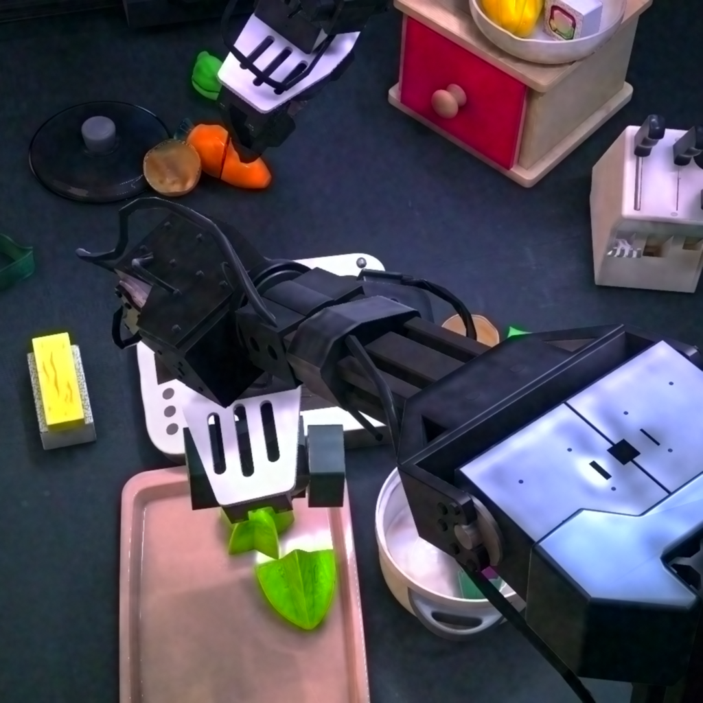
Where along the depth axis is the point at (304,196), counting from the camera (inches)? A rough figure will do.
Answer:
46 inches
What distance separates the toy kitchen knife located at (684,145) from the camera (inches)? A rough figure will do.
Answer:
40 inches
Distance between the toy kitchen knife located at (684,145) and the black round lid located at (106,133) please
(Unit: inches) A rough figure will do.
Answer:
18 inches
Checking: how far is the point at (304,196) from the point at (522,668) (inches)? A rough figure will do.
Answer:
17 inches
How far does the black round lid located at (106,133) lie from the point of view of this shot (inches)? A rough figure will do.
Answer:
46 inches
